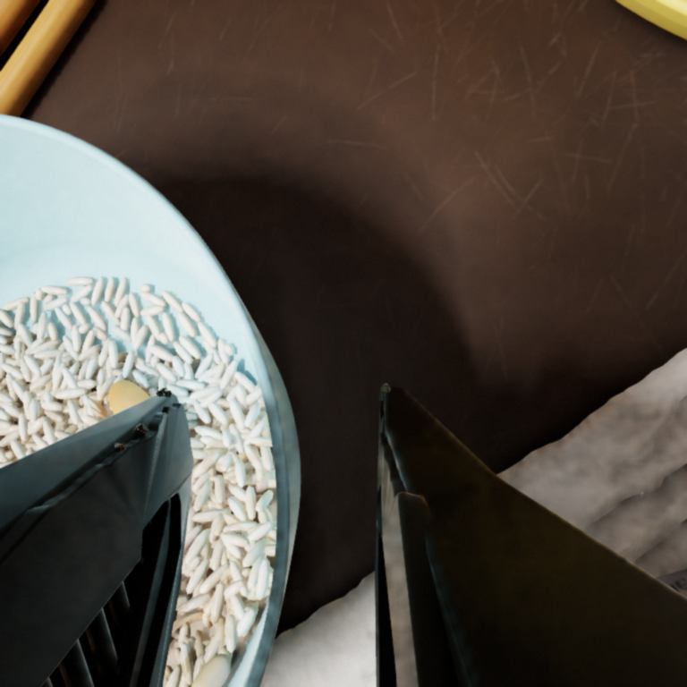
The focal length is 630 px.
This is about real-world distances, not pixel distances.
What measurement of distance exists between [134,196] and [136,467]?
0.165 ft

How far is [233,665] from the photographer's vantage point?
0.105 metres

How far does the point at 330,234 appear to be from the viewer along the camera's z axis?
13.2 cm

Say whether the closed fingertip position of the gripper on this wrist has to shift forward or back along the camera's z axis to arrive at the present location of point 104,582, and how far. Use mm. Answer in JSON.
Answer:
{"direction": "back", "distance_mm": 32}

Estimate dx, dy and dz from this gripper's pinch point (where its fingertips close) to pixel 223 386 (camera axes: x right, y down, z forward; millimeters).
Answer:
(-16, -5, 42)

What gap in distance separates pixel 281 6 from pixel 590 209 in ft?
0.264

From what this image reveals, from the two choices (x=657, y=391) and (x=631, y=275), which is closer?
(x=657, y=391)

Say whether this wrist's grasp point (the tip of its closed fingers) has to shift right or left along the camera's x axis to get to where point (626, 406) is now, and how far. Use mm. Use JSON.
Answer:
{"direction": "right", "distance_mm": 54}

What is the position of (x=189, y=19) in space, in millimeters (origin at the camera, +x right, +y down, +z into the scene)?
(-35, -74, 144)

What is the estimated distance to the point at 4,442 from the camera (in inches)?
5.06

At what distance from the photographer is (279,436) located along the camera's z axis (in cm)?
8.1

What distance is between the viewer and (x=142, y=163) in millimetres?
143

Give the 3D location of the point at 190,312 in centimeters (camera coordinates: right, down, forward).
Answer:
(-3.2, -0.6, 13.2)

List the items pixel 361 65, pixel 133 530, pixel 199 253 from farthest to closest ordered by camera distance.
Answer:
pixel 361 65 > pixel 199 253 > pixel 133 530

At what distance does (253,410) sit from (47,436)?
0.042 meters

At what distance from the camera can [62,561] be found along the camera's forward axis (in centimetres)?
4.6

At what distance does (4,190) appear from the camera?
0.116 m

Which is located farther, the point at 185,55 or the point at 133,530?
the point at 185,55

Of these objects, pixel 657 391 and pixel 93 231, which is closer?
pixel 657 391

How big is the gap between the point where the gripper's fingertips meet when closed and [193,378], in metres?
0.050

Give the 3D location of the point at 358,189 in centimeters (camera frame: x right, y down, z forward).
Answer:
(0.3, -3.2, 13.2)

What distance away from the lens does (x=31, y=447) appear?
5.04 inches

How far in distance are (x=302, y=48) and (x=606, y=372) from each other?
0.093m

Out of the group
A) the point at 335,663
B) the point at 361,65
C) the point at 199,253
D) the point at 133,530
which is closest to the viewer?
the point at 133,530

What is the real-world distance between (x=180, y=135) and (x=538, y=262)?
83mm

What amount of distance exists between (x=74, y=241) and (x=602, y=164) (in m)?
0.109

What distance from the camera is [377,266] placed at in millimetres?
130
